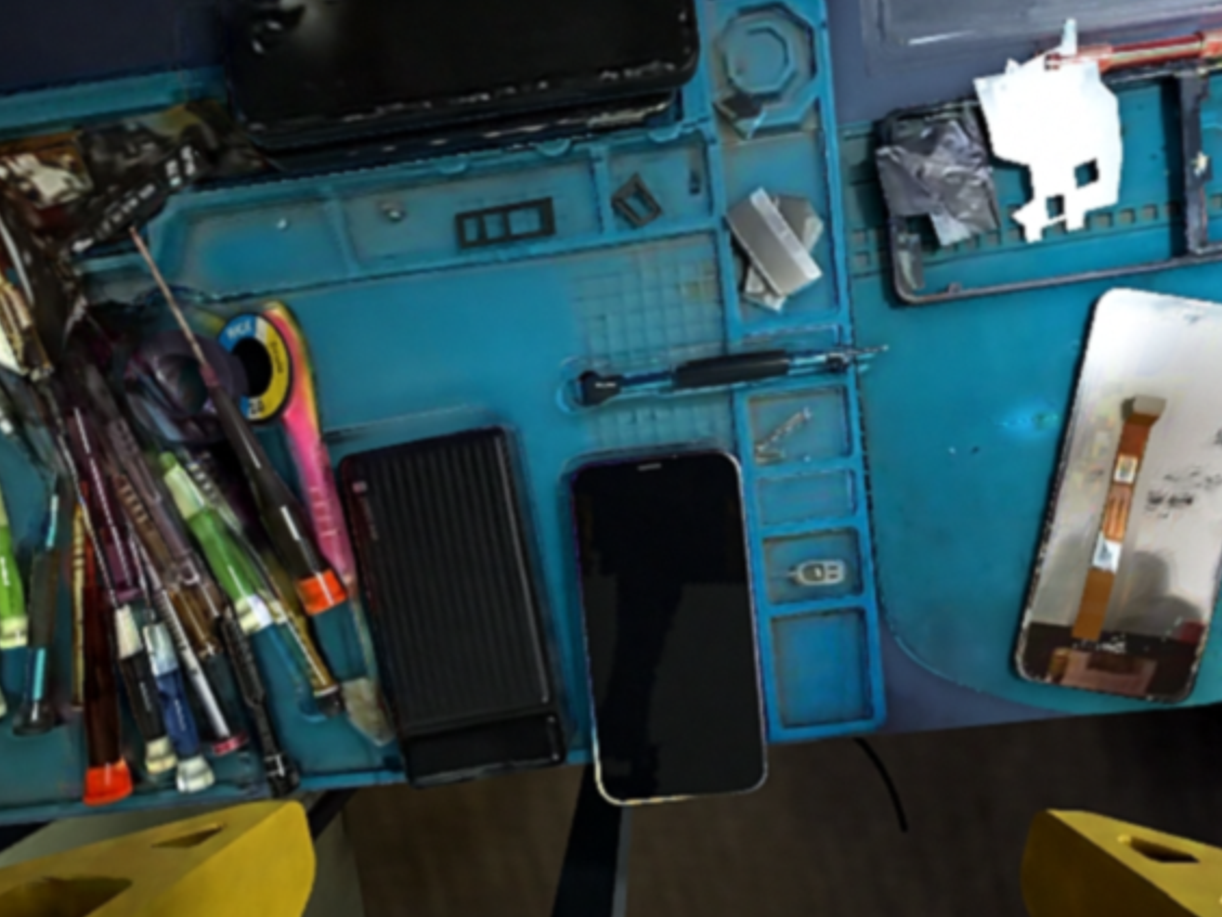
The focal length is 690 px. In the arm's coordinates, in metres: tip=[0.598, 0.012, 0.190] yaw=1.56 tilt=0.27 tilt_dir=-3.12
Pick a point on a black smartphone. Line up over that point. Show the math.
Black smartphone: at (674, 655)
Spot straight below the gripper: (658, 574)
Gap right in the picture ≈ 0.007 m
Gap up in the picture ≈ -0.033 m
Picture right, in the arm's axes = (cos(yaw), sin(yaw)) = (cos(1.56), sin(1.56)) = (0.011, 1.000)
Picture up, in the arm's axes = (-sin(yaw), cos(yaw)) = (-1.000, 0.011)
Move = gap right × picture right + gap up × picture up = 0.007 × (0.011, 1.000) + (-0.033) × (-1.000, 0.011) = (0.033, 0.007) m
New position = tip + move = (0.598, 0.012) + (0.033, 0.007) = (0.631, 0.019) m
Distance to move = √(0.033² + 0.007²) = 0.034 m
Already lined up (within 0.02 m)? 0.034 ≥ 0.02, so no
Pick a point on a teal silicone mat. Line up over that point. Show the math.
Teal silicone mat: at (941, 386)
Spot straight below the gripper: (658, 574)
Gap right in the picture ≈ 0.111 m
Gap up in the picture ≈ 0.073 m
Picture right, in the arm's axes = (cos(yaw), sin(yaw)) = (cos(1.56), sin(1.56)) = (0.011, 1.000)
Picture up, in the arm's axes = (-sin(yaw), cos(yaw)) = (-1.000, 0.011)
Move = gap right × picture right + gap up × picture up = 0.111 × (0.011, 1.000) + 0.073 × (-1.000, 0.011) = (-0.072, 0.112) m
New position = tip + move = (0.598, 0.012) + (-0.072, 0.112) = (0.526, 0.124) m
Distance to move = √((-0.072)² + 0.112²) = 0.133 m
Already lined up (within 0.02 m)? 0.133 ≥ 0.02, so no
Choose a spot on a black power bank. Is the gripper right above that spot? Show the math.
Black power bank: at (499, 673)
Spot straight below the gripper: (658, 574)
Gap right in the picture ≈ -0.060 m
Gap up in the picture ≈ -0.036 m
Picture right, in the arm's axes = (cos(yaw), sin(yaw)) = (cos(1.56), sin(1.56)) = (0.011, 1.000)
Picture up, in the arm's axes = (-sin(yaw), cos(yaw)) = (-1.000, 0.011)
Move = gap right × picture right + gap up × picture up = -0.060 × (0.011, 1.000) + (-0.036) × (-1.000, 0.011) = (0.035, -0.060) m
New position = tip + move = (0.598, 0.012) + (0.035, -0.060) = (0.633, -0.048) m
Distance to move = √(0.035² + (-0.060)²) = 0.069 m
Lined up (within 0.02 m)? 0.069 ≥ 0.02, so no
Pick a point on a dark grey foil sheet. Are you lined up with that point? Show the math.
Dark grey foil sheet: at (947, 170)
Spot straight below the gripper: (658, 574)
Gap right in the picture ≈ 0.107 m
Gap up in the picture ≈ 0.153 m
Picture right, in the arm's axes = (cos(yaw), sin(yaw)) = (cos(1.56), sin(1.56)) = (0.011, 1.000)
Picture up, in the arm's axes = (-sin(yaw), cos(yaw)) = (-1.000, 0.011)
Move = gap right × picture right + gap up × picture up = 0.107 × (0.011, 1.000) + 0.153 × (-1.000, 0.011) = (-0.152, 0.109) m
New position = tip + move = (0.598, 0.012) + (-0.152, 0.109) = (0.446, 0.121) m
Distance to move = √((-0.152)² + 0.109²) = 0.187 m
Lined up (within 0.02 m)? 0.187 ≥ 0.02, so no
